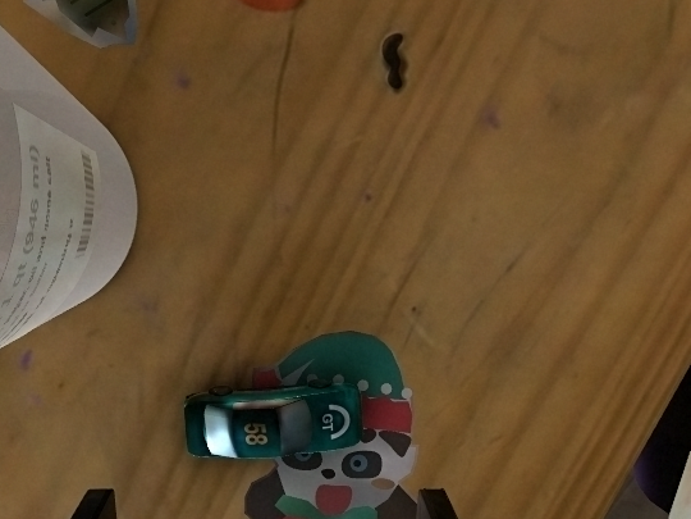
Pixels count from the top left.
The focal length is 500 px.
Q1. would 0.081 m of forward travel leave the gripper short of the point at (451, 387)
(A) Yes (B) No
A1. (B)

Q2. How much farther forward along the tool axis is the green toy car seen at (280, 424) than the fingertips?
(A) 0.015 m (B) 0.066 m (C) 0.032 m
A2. (C)

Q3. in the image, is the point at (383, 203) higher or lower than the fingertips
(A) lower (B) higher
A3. (B)

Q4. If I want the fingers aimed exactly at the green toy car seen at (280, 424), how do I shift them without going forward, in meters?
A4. 0.004 m to the right; 0.003 m up

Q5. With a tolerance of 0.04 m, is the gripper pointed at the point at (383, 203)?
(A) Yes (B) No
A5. (B)

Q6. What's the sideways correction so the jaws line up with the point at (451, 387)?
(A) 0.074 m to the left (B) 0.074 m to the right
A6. (B)

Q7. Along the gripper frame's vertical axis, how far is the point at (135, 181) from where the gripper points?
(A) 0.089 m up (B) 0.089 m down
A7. (A)

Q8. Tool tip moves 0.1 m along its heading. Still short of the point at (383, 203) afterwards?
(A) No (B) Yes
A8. (A)

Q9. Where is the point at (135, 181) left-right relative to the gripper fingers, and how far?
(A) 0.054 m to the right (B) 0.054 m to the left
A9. (B)

